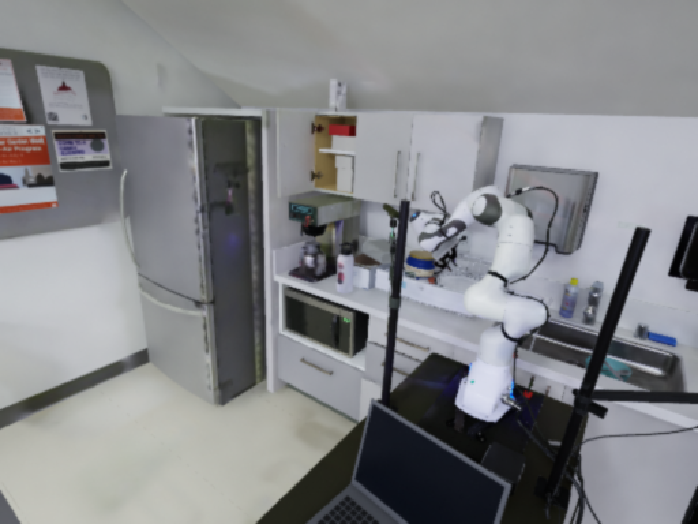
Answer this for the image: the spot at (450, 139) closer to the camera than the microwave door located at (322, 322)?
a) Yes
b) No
a

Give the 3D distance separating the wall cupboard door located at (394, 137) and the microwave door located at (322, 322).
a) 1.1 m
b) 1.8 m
a

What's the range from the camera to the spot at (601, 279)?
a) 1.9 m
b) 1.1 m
a

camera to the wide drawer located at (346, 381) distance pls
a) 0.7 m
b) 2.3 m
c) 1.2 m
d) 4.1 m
b

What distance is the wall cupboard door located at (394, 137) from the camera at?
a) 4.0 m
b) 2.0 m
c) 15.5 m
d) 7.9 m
b

